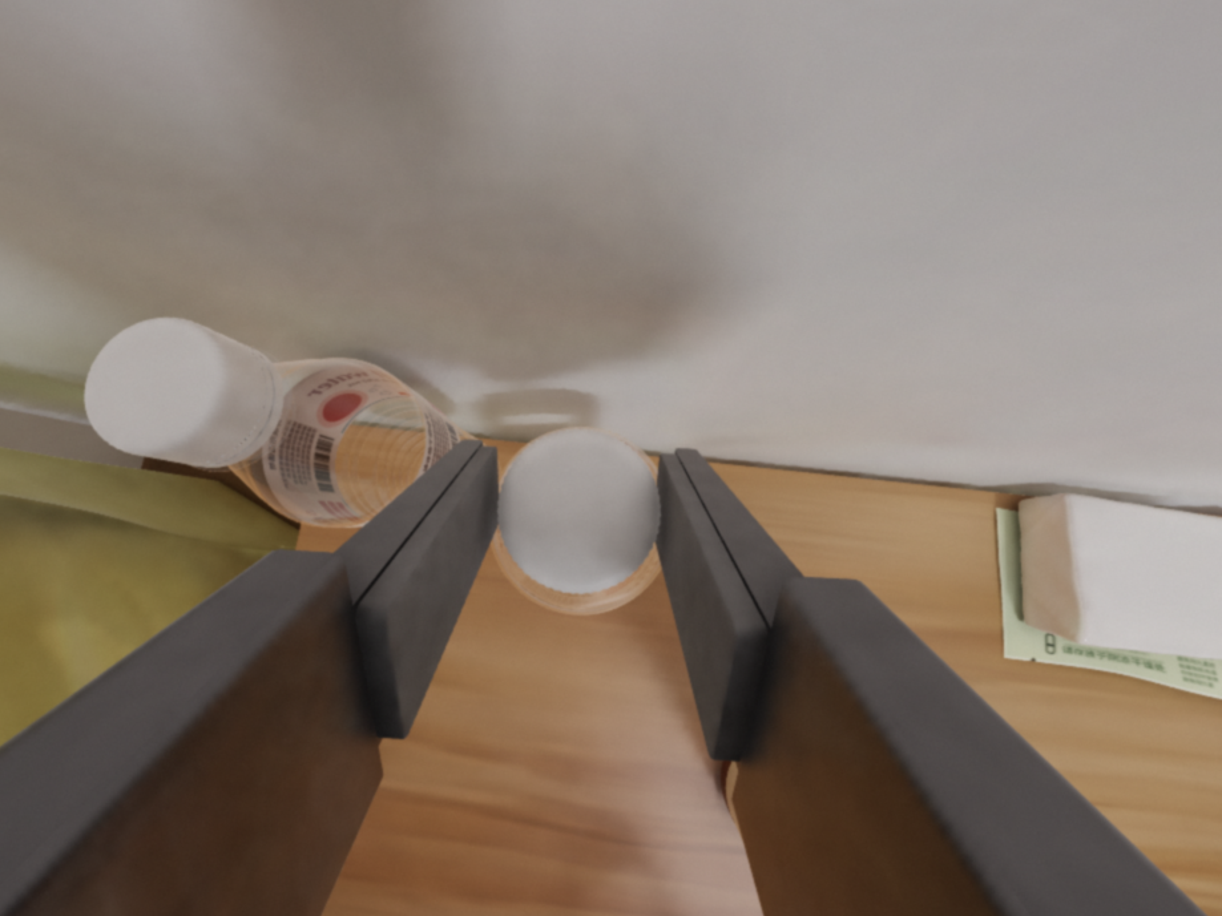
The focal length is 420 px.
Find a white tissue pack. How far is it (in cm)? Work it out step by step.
Location: (1144, 582)
Endpoints: (1127, 649), (1146, 505)
Apparent span = √((1146 − 1127)² + (649 − 505)²) = 145 px
Actual span ≈ 8.5 cm
Depth = focal length × actual span ÷ apparent span = 420 × 8.5 ÷ 145 = 24.6 cm
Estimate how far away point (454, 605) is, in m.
0.060
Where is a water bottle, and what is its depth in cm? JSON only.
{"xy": [337, 450], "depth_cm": 12.3}
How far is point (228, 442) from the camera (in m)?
0.094
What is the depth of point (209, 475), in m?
0.466
